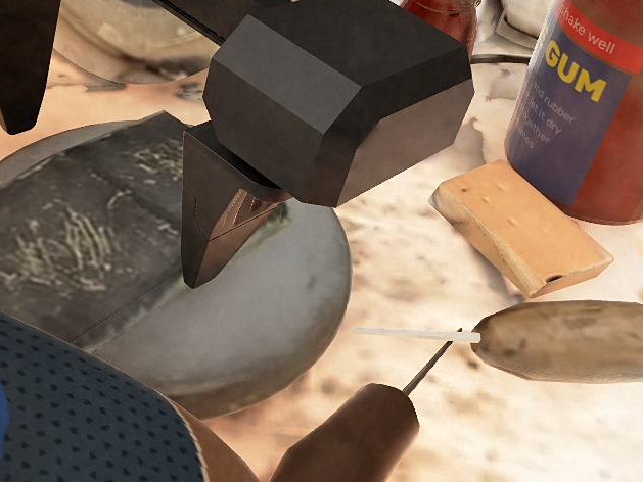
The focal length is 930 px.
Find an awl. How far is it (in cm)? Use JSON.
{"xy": [641, 342], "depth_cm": 29.8}
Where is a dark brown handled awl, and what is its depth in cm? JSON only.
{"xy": [372, 454], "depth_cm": 24.9}
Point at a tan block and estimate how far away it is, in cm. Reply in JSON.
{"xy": [527, 241], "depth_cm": 34.0}
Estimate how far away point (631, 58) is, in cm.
31.8
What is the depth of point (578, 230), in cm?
35.0
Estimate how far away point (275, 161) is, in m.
0.203
